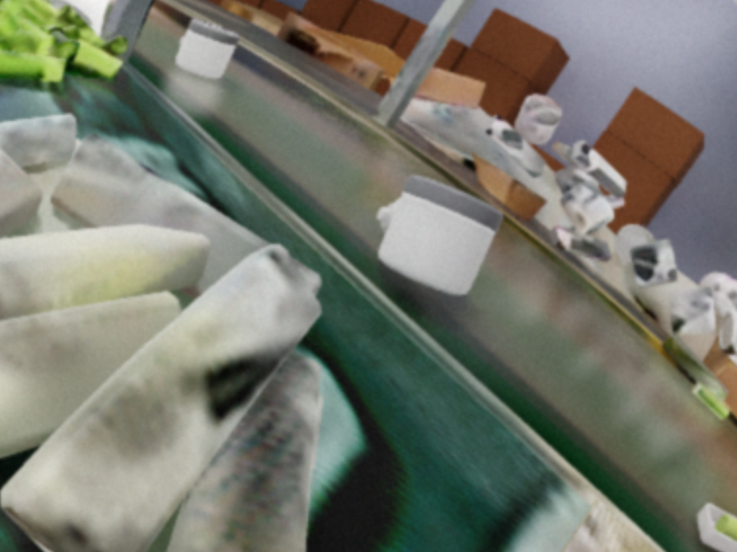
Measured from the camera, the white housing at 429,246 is 244 mm away.
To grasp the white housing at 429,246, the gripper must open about 52 mm.
